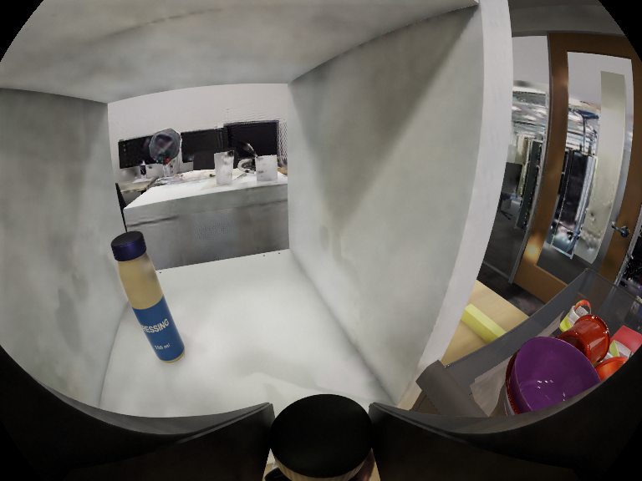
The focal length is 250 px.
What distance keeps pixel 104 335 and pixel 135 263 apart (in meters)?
0.166

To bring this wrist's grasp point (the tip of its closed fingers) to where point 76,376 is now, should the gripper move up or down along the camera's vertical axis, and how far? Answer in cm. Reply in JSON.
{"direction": "down", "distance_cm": 7.6}

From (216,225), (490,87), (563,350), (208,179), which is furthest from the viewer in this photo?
(208,179)

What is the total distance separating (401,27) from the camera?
5.32 inches

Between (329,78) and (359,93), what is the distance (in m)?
0.073

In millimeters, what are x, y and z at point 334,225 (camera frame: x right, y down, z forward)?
(17, -18, 307)

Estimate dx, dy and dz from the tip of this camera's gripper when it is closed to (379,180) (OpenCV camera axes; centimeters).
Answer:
(5.1, -11.9, 12.2)

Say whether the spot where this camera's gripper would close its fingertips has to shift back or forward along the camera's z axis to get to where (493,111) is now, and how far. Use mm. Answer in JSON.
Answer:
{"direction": "forward", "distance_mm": 22}

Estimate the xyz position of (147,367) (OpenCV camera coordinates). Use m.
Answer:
(-0.218, 0.160, 0.237)

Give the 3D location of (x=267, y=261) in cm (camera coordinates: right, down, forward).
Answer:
(-10.6, 4.2, 49.1)

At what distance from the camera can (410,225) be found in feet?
0.588

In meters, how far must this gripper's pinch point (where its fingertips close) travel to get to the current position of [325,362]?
0.209

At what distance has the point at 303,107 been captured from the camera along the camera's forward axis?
34.3 cm

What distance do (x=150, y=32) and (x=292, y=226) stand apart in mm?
411

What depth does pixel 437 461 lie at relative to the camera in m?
0.030

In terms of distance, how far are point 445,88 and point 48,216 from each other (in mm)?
371

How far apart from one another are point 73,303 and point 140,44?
0.905 feet

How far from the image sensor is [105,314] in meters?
0.258

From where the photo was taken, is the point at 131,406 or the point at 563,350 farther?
the point at 563,350

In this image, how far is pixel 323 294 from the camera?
0.380m

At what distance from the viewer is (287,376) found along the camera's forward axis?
258mm

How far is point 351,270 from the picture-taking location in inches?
11.10

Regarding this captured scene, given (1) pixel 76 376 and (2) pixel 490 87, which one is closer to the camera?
(2) pixel 490 87

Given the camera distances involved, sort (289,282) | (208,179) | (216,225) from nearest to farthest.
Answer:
1. (289,282)
2. (216,225)
3. (208,179)

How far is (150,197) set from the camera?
0.634m

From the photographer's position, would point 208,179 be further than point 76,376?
Yes

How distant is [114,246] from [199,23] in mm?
202
